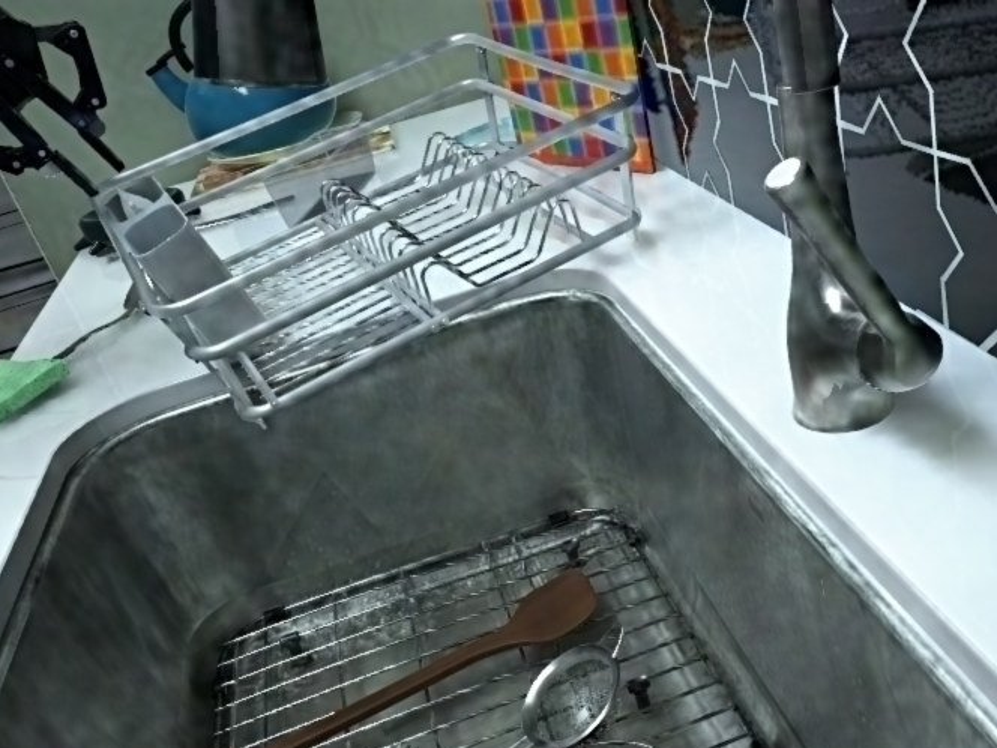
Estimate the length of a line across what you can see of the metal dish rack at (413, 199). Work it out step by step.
True size ~ 36.5 cm
Edge pixels: (157, 317), (639, 92)
Size in the image = sqrt((639 - 157)**2 + (317 - 92)**2) = 532 px
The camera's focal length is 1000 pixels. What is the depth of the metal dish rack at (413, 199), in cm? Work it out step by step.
Distance = focal length * true size / size in the image = 1000 * 36.5 / 532 = 68.6 cm
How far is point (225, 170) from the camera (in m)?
1.39
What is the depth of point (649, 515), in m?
0.86
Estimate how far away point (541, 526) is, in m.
0.91
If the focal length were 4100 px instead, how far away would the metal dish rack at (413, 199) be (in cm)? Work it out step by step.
Distance = focal length * true size / size in the image = 4100 * 36.5 / 532 = 281.3 cm
